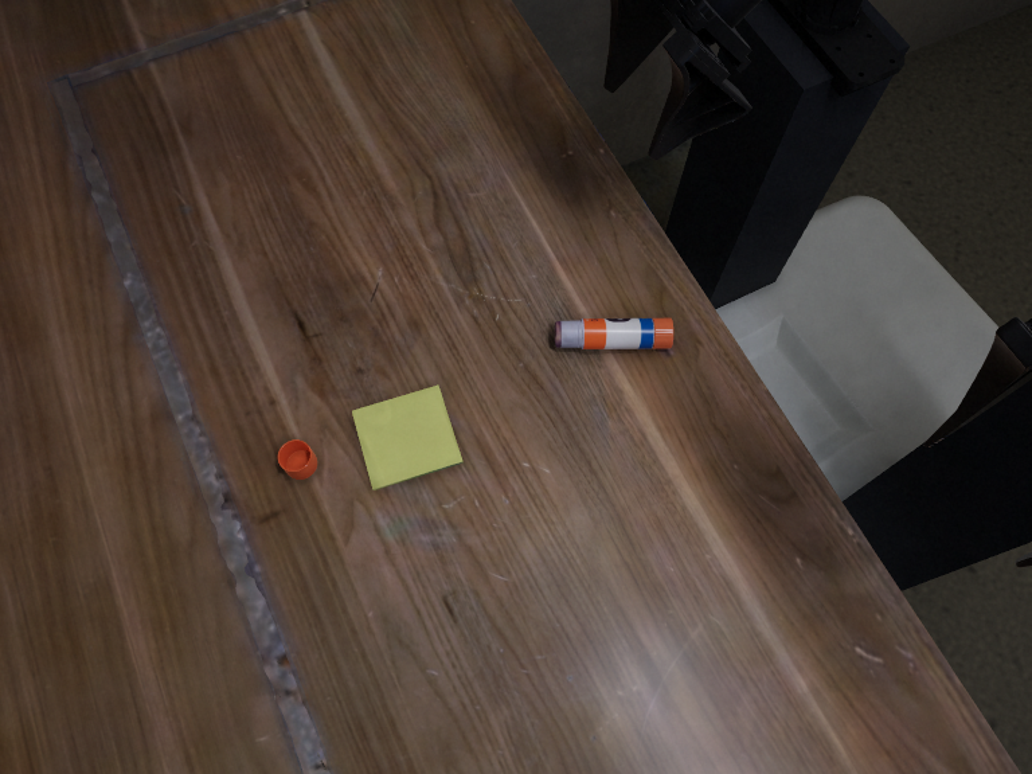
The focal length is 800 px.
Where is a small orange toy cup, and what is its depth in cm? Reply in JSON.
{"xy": [301, 462], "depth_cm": 68.6}
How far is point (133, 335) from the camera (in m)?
0.736
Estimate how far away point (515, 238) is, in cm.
77.9
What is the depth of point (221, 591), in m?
0.645
